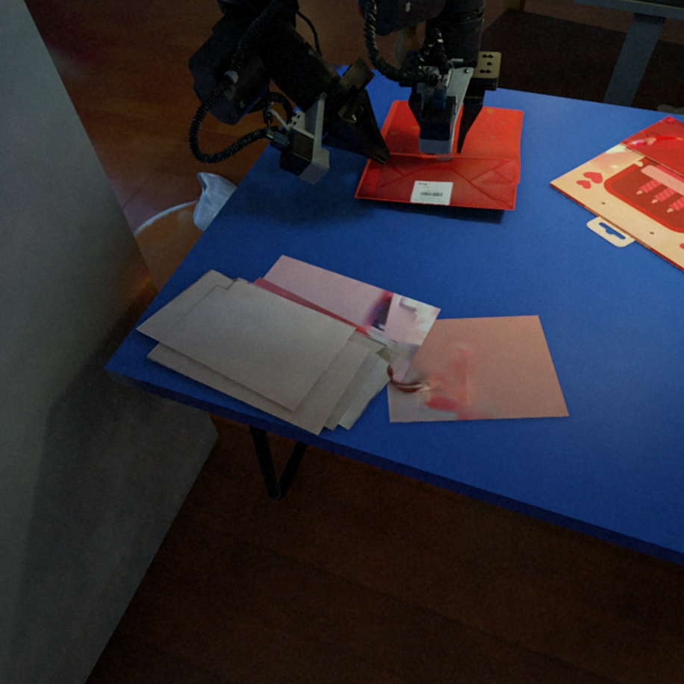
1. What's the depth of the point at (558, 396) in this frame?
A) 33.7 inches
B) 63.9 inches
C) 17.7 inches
C
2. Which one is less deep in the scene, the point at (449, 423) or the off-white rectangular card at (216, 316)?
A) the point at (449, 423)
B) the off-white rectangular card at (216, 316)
A
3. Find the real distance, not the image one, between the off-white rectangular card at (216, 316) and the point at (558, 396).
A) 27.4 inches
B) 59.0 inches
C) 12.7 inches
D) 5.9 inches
C
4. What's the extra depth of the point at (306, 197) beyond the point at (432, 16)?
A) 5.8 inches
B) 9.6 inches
A
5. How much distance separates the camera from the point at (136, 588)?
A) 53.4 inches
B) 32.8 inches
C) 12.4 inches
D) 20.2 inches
B
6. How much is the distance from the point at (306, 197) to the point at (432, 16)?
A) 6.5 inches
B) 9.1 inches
B
